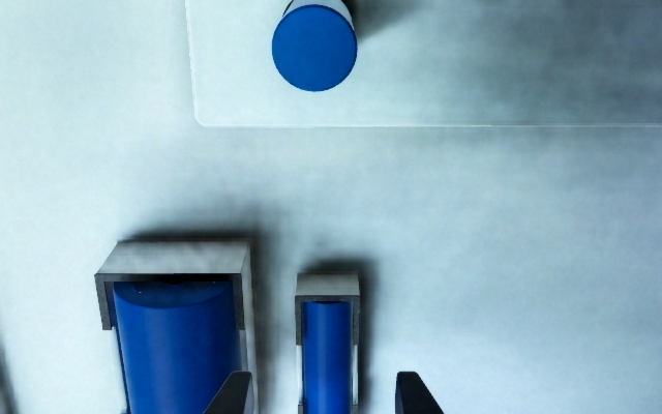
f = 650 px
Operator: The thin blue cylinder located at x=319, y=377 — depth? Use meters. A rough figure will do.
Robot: About 0.19 meters.
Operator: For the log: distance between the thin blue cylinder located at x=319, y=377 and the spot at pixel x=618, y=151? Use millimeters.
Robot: About 107 millimeters.
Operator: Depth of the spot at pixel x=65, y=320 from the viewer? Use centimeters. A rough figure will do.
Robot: About 20 centimeters.
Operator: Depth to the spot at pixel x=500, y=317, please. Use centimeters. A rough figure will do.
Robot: About 20 centimeters.
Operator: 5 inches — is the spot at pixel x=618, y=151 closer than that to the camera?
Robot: No.
